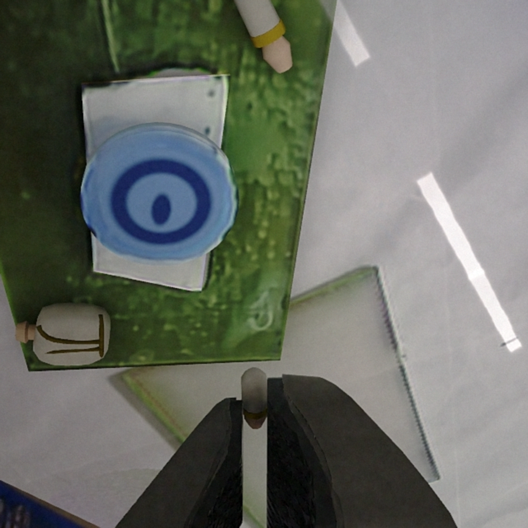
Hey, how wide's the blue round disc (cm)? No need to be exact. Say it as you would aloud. Three centimetres.
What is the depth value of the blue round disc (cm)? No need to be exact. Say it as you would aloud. Ten centimetres.
